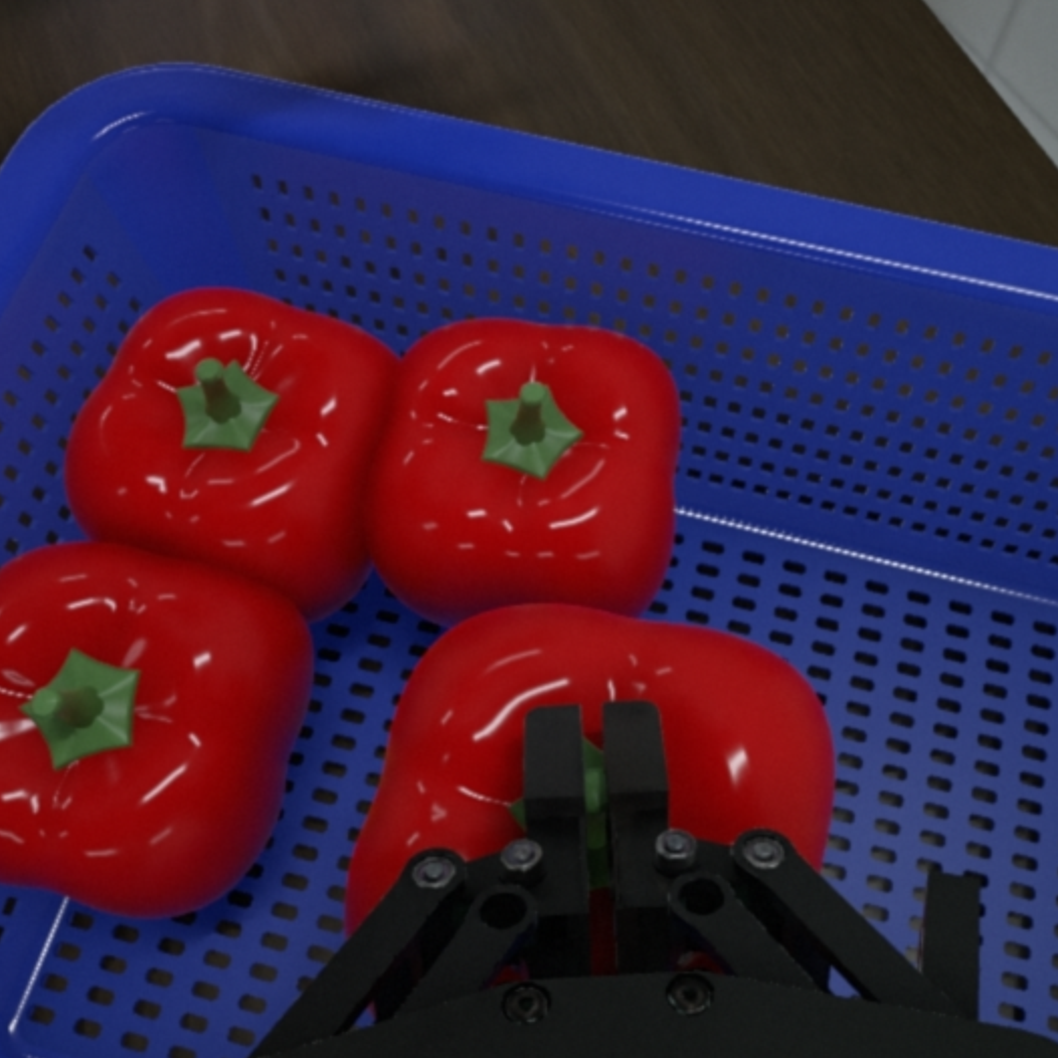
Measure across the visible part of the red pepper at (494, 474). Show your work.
Real size ≈ 6.8 cm
Edges: (372, 467), (673, 485)
Apparent size = √((673 − 372)² + (485 − 467)²) = 302 px
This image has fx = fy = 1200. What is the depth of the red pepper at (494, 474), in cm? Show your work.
Distance = focal length × real size / apparent size = 1200 × 6.8 / 302 = 27.0 cm
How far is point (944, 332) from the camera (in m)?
0.290
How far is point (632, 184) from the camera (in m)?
0.289
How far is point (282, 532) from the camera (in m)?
0.263
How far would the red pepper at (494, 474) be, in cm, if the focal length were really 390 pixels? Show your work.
Distance = focal length × real size / apparent size = 390 × 6.8 / 302 = 8.8 cm
